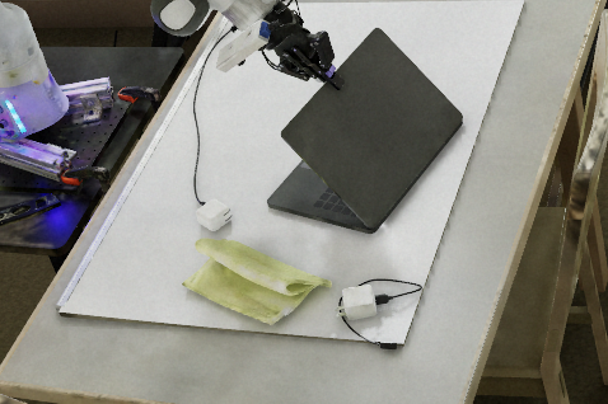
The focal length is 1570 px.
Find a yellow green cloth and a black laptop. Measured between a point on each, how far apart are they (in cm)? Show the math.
Yellow green cloth: at (258, 275), depth: about 244.6 cm
Black laptop: at (405, 109), depth: about 262.2 cm
Difference across the image: about 36.8 cm
Depth difference = 262.2 - 244.6 = 17.6 cm
Total distance = sqrt(difference across the image^2 + depth difference^2) = sqrt(36.8^2 + 17.6^2) = 40.8 cm
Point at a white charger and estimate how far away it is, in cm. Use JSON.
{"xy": [211, 216], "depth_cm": 262.6}
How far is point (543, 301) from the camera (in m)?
2.73
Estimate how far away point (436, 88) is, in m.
2.67
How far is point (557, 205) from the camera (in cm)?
329.6
